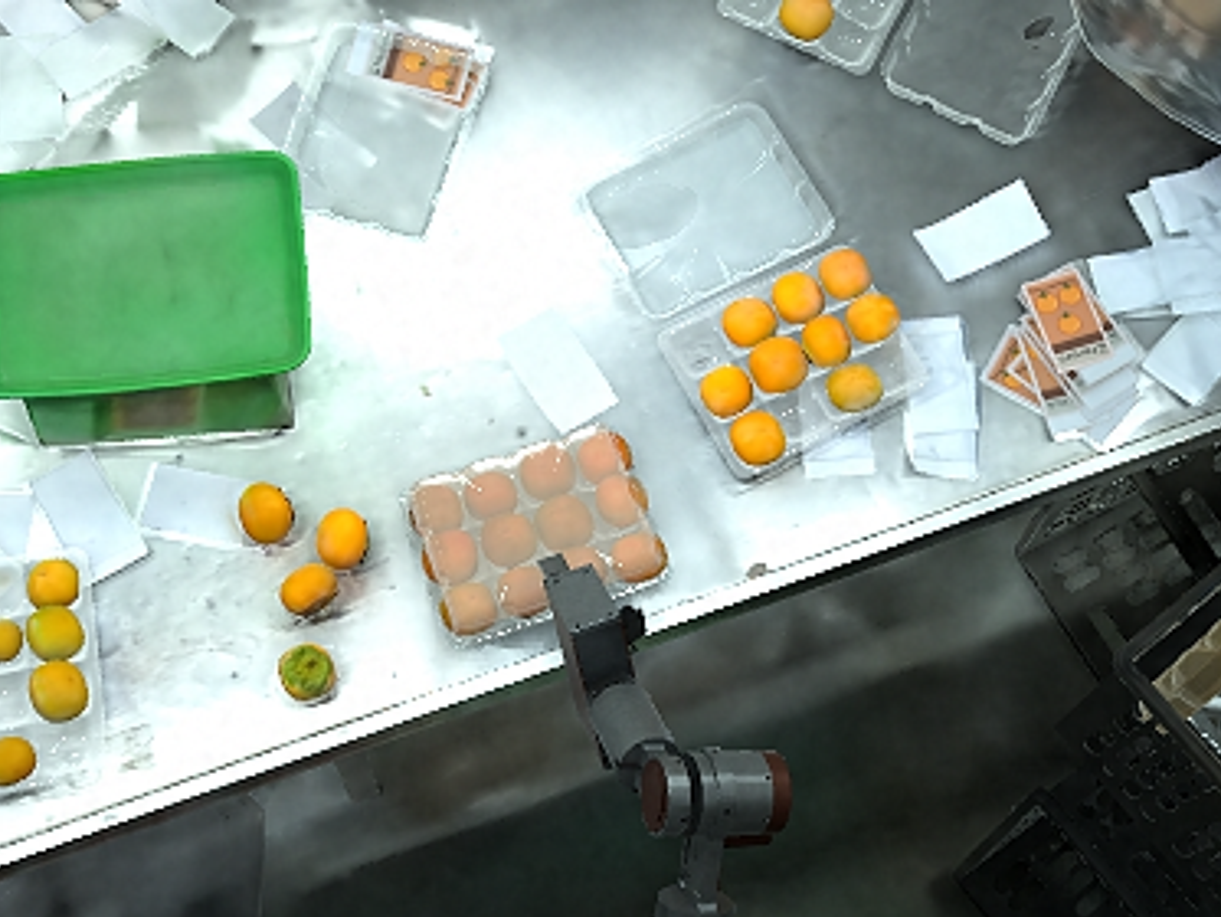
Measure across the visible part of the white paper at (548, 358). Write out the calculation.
True size: about 11.7 cm
Edges: (524, 321), (589, 419)
Size in the image = sqrt((589 - 524)^2 + (419 - 321)^2) = 118 px
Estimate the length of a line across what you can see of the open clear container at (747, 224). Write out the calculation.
True size: about 20.7 cm
Edges: (607, 258), (798, 163)
Size in the image = sqrt((798 - 607)^2 + (258 - 163)^2) = 213 px
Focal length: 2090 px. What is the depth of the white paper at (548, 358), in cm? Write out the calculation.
Depth = focal length * true size / size in the image = 2090 * 11.7 / 118 = 207.2 cm
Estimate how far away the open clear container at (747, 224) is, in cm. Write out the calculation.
Depth = focal length * true size / size in the image = 2090 * 20.7 / 213 = 203.1 cm
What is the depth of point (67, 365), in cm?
183.6
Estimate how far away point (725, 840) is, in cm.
165.0
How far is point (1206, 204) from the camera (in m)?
2.073
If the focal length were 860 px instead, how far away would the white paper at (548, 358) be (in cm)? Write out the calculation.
Depth = focal length * true size / size in the image = 860 * 11.7 / 118 = 85.3 cm
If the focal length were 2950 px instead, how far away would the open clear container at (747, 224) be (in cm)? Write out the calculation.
Depth = focal length * true size / size in the image = 2950 * 20.7 / 213 = 286.7 cm
